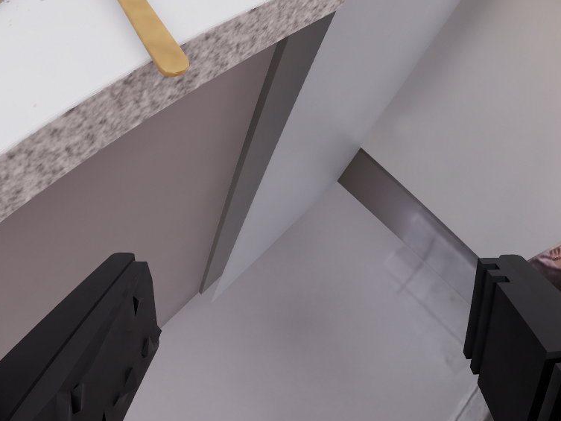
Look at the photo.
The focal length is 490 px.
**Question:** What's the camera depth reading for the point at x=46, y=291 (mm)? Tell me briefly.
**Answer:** Roughly 368 mm from the viewpoint.

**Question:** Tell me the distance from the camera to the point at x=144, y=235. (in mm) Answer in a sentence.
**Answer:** I'd say 474 mm.

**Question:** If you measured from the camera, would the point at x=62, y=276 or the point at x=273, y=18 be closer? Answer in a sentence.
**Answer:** Pretty sure it's the point at x=273, y=18.

